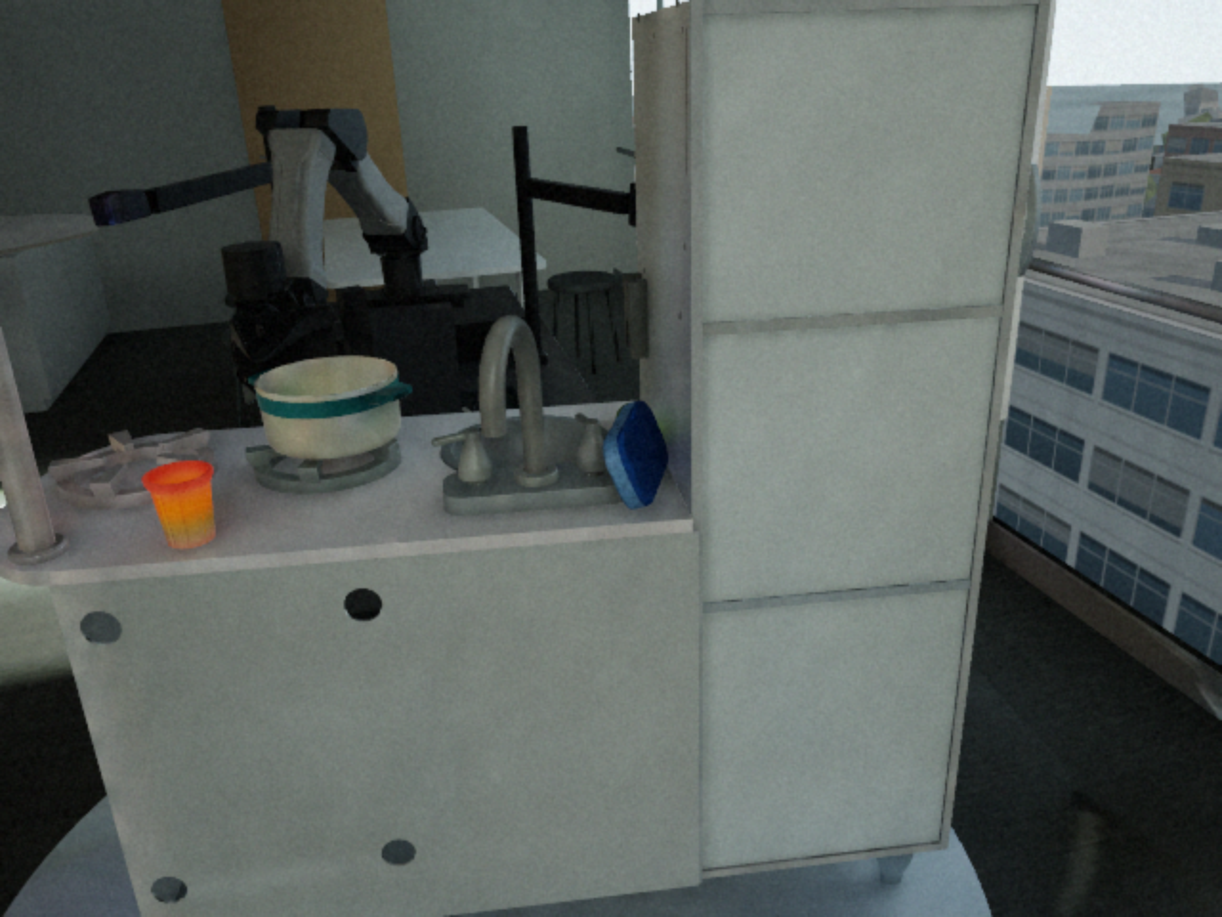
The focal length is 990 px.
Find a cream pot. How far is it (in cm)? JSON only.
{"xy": [363, 392], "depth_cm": 84.8}
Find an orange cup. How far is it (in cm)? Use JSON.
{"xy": [188, 497], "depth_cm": 75.1}
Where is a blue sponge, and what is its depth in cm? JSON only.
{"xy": [629, 459], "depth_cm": 78.2}
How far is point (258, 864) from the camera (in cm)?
86.3
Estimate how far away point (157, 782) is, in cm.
82.0
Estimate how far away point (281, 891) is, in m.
0.877
